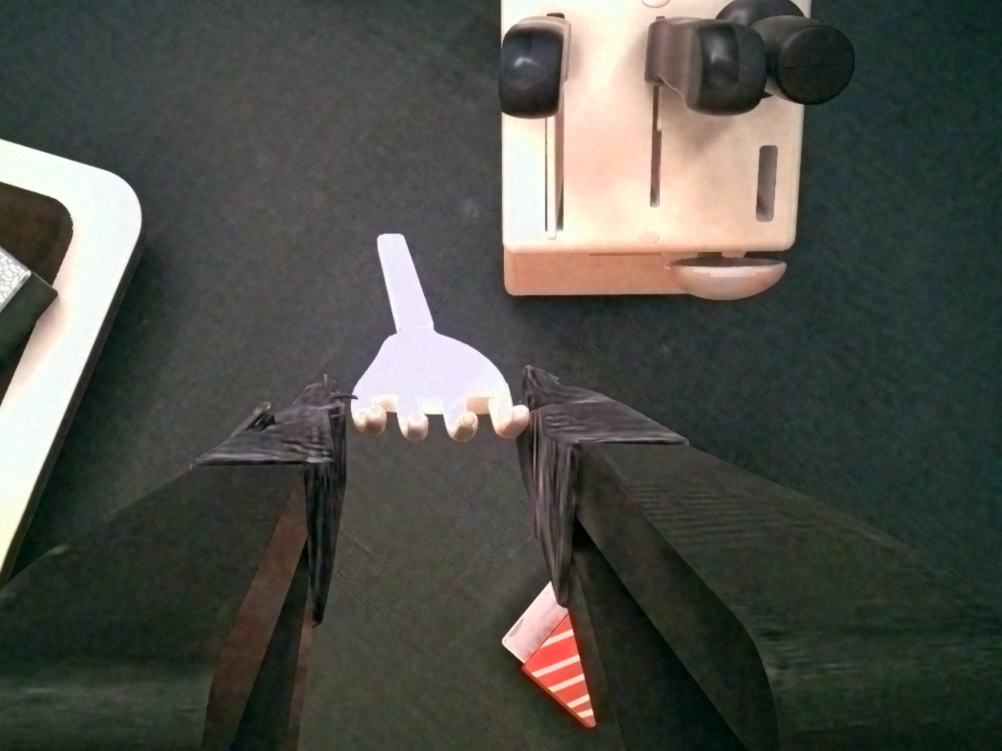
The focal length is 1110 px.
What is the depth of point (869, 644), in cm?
7.5
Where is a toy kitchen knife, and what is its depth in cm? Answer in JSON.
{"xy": [718, 82], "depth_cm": 20.8}
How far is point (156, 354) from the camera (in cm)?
38.6
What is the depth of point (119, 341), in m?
0.388
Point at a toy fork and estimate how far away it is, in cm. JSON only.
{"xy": [397, 384], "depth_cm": 15.9}
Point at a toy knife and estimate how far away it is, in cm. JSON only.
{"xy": [537, 40], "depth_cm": 21.3}
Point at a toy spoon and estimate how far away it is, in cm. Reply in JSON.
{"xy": [713, 273], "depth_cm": 27.4}
